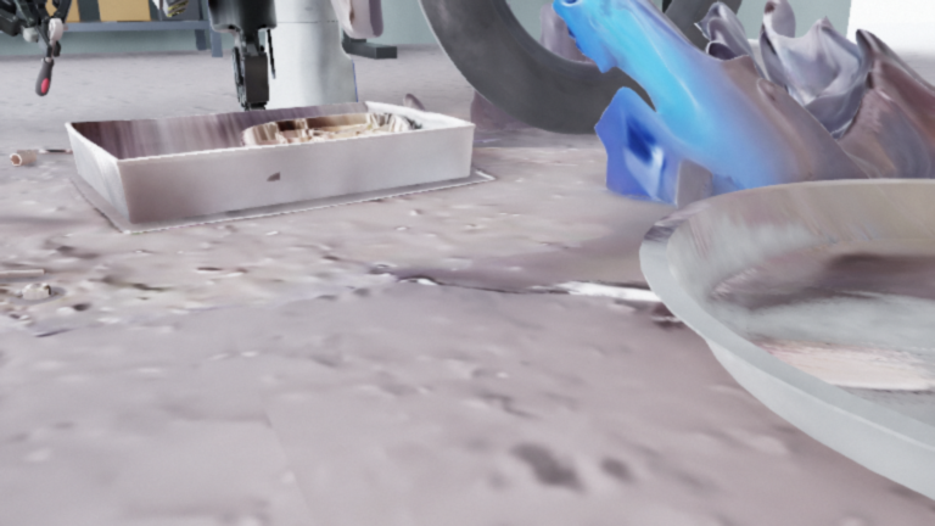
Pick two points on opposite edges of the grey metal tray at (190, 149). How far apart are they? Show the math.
True span ≈ 37.6 cm
Opposite edges: (79, 174), (472, 146)
Span in the image = √((472 − 79)² + (174 − 146)²) = 394 px
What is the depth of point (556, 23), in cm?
108.9
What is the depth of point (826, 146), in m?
0.623
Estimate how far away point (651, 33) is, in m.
0.706
